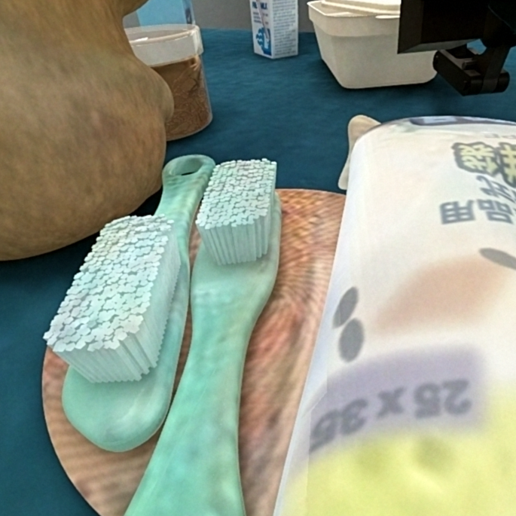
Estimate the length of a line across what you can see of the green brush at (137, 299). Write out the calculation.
Physical size ≈ 3.5 cm
Endpoints: (71, 286), (187, 309)
Apparent size = √((187 - 71)² + (309 - 286)²) = 118 px
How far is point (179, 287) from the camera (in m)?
0.116
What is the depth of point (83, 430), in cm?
8.2
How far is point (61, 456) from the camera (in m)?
0.086
